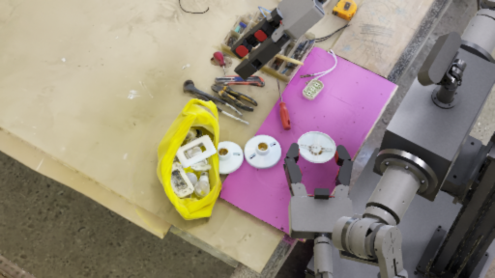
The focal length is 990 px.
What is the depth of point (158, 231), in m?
2.933
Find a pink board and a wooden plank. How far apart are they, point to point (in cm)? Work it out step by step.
Pink board: at (363, 99), depth ≈ 313.4 cm
Wooden plank: at (389, 26), depth ≈ 326.8 cm
Offset across the image ≈ 26.8 cm
Depth offset = 326.8 − 313.4 = 13.4 cm
Total distance = √(offset across the image² + depth offset²) = √(26.8² + 13.4²) = 30.0 cm
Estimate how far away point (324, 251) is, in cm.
269.4
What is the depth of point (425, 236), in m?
3.273
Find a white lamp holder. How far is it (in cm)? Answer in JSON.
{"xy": [313, 146], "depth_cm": 292.9}
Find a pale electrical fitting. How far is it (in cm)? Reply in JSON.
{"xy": [309, 89], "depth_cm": 313.5}
